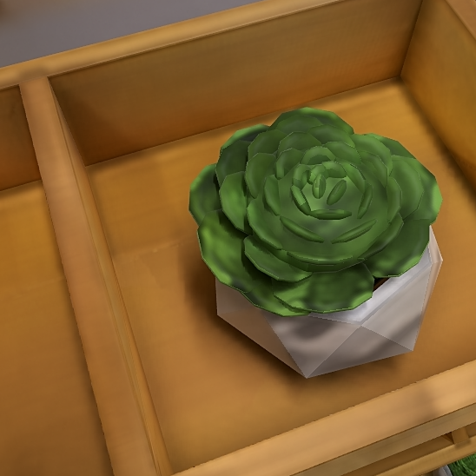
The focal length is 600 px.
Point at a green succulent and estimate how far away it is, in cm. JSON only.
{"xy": [290, 220], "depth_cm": 14.1}
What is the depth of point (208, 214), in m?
0.15
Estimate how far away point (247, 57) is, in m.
0.19
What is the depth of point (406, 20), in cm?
20.5
